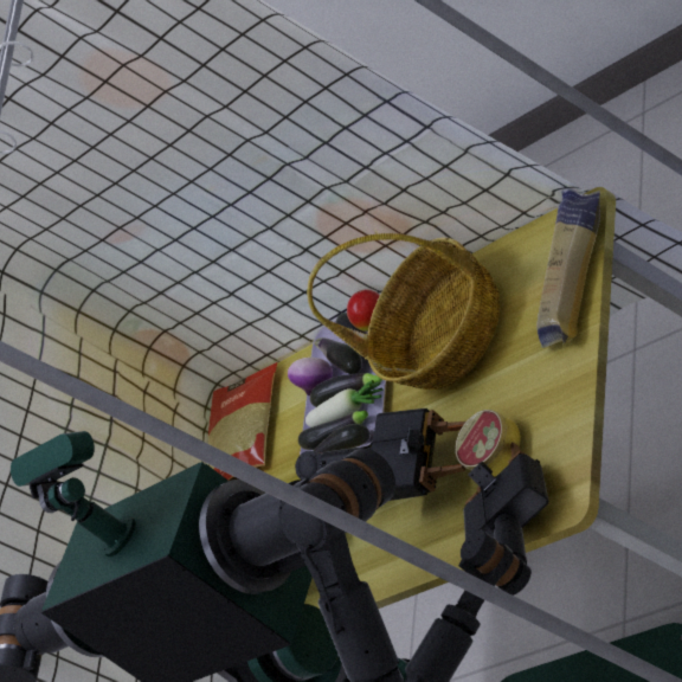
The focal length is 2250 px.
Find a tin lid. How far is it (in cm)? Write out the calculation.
Location: (473, 443)
Endpoints: (463, 466), (498, 413)
Size in the image = sqrt((498 - 463)^2 + (466 - 413)^2) = 64 px
Physical size ≈ 9.9 cm
Distance from the camera = focal length * physical size / size in the image = 2250 * 9.9 / 64 = 348.0 cm
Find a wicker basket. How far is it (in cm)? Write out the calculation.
Location: (413, 319)
Endpoints: (347, 241), (476, 363)
Size in the image = sqrt((476 - 347)^2 + (363 - 241)^2) = 178 px
Physical size ≈ 29.4 cm
Distance from the camera = focal length * physical size / size in the image = 2250 * 29.4 / 178 = 371.6 cm
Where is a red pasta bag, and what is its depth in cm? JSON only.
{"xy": [235, 437], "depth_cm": 406.3}
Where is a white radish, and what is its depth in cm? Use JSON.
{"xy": [347, 406], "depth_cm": 382.1}
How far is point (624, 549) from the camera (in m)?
4.29
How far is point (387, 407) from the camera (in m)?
3.79
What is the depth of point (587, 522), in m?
3.28
